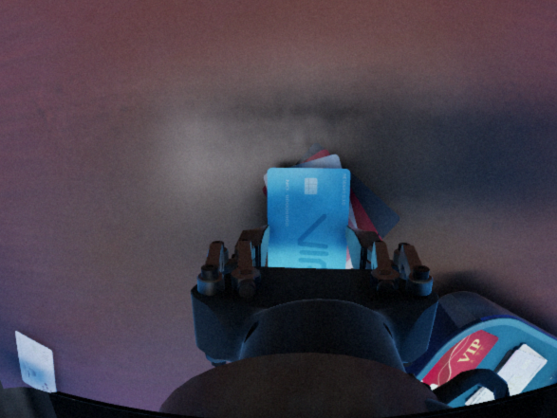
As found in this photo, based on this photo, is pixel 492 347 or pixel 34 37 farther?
pixel 492 347

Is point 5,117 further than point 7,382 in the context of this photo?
No

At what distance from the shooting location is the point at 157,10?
22.9 cm

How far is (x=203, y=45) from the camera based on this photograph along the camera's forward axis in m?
0.235

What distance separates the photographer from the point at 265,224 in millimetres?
265

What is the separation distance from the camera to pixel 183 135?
0.252 metres

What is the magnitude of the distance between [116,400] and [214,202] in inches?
10.15

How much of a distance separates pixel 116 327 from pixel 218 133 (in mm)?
203

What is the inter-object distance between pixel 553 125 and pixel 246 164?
25.4 centimetres

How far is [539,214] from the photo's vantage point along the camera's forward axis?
25.1 cm

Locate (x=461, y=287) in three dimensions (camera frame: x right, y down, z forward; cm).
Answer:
(15.3, 6.7, 27.1)

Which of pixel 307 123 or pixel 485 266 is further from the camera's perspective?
pixel 485 266

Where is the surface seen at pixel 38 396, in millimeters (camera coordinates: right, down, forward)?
(-14, 11, 15)

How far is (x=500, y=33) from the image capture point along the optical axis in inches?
8.54

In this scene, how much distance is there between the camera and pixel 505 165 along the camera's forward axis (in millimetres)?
243

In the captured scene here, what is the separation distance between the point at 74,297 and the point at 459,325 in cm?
32.3

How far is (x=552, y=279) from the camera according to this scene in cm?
26.5
